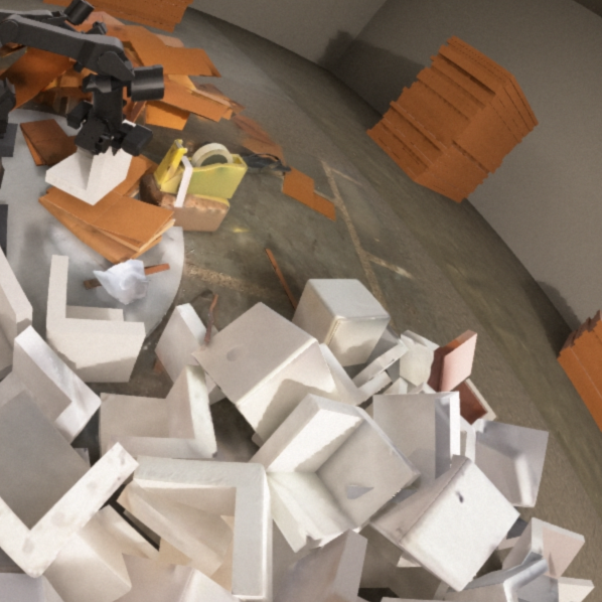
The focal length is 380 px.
i need the depth for point x=33, y=345
Point x=33, y=345 sits about 432 mm away.

Is it the case that point x=458, y=517 lies farther from the camera than point x=172, y=120? Reply YES or NO.
NO

Between point x=201, y=533 and point x=442, y=447, which is further from where the shot was taken?
Looks like point x=442, y=447.

which one is more distant point x=497, y=445 or point x=61, y=380
Point x=497, y=445 lies farther out.

Tell me the distance between point x=172, y=120 and point x=33, y=345.
I'd say 1252 mm.

how far is it point x=497, y=445 to point x=442, y=447
Roughly 238 mm.

Give the 3D distance separating point x=61, y=380 and point x=458, y=517.
Estimated: 576 mm.

